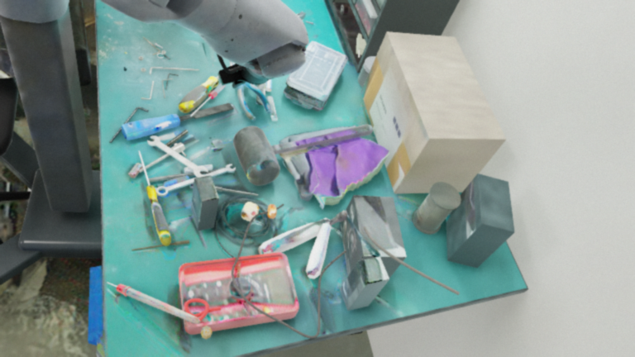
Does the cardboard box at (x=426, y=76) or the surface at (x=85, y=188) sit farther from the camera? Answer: Looks like the surface at (x=85, y=188).
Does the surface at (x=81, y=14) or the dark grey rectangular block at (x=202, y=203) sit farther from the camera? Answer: Looks like the surface at (x=81, y=14).
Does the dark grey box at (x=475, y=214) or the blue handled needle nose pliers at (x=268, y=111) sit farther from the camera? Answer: Looks like the blue handled needle nose pliers.
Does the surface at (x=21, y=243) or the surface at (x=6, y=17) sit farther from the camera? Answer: Looks like the surface at (x=21, y=243).
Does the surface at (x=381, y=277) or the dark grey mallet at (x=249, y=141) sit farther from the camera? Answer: Looks like the dark grey mallet at (x=249, y=141).
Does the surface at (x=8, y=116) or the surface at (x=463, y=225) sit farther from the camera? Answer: Looks like the surface at (x=8, y=116).
